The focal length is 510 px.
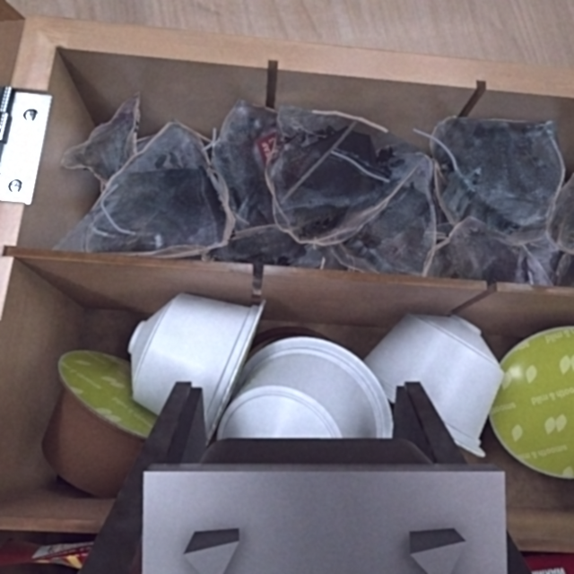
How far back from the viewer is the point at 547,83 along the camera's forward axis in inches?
6.75

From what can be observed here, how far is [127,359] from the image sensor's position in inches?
7.95

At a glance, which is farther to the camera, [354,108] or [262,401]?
[354,108]

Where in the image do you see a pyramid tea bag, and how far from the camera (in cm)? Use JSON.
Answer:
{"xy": [319, 186], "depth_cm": 16.0}

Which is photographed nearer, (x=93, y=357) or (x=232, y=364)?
(x=232, y=364)

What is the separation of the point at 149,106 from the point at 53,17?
40 millimetres

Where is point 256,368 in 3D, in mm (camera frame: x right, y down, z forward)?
(-10, 26, 165)

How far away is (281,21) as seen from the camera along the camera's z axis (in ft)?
0.852

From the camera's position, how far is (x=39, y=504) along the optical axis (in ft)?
0.477

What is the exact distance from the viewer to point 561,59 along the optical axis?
267 millimetres

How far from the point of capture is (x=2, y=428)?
0.143 m

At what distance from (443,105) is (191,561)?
17.6cm

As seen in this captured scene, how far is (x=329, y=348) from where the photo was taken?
0.159 meters

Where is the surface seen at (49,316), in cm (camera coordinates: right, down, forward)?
(-7.9, 1.0, 17.1)

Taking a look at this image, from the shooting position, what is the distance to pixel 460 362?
159 mm

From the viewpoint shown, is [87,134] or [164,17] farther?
[164,17]

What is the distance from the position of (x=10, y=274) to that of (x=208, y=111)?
0.300 ft

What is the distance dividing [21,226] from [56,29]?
0.067 meters

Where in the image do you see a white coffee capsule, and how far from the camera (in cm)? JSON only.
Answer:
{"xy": [174, 344], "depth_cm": 15.0}
